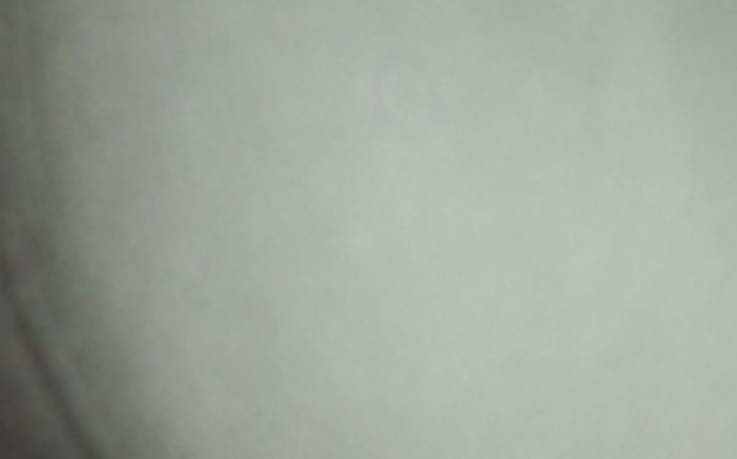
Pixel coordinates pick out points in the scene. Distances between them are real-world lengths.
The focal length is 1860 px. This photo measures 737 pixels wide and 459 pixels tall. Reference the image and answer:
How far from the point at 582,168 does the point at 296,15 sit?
0.156ft

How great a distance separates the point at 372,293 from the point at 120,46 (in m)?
0.05

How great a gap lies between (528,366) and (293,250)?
4.0 centimetres

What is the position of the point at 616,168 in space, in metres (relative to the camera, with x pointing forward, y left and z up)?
(0.213, -0.029, 0.007)

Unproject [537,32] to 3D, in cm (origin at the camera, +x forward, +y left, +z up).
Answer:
(21.7, -2.0, 2.3)

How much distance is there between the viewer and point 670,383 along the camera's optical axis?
8.40 inches

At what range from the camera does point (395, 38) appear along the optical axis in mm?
231

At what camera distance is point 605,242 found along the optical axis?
8.49 inches

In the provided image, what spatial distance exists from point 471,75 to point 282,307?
4.8 centimetres

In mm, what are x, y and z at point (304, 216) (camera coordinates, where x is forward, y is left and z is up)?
(248, 8, 2)

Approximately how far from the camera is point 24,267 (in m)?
0.29

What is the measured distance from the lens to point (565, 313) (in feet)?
0.73

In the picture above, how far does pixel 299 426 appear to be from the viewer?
0.26 metres

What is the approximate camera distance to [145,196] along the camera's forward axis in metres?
0.27

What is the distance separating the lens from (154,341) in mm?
273

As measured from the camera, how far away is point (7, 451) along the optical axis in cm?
28.3
